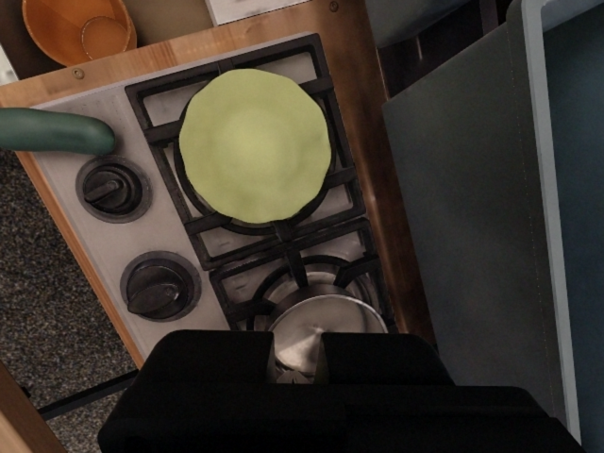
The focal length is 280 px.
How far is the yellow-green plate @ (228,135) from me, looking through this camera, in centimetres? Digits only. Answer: 18.3
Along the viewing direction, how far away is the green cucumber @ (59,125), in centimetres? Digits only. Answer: 16.8
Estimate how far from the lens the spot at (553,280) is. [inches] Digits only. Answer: 3.1
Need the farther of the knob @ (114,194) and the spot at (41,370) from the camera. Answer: spot at (41,370)
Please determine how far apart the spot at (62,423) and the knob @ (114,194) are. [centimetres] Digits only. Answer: 99.1
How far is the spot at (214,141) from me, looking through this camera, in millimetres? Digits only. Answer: 181
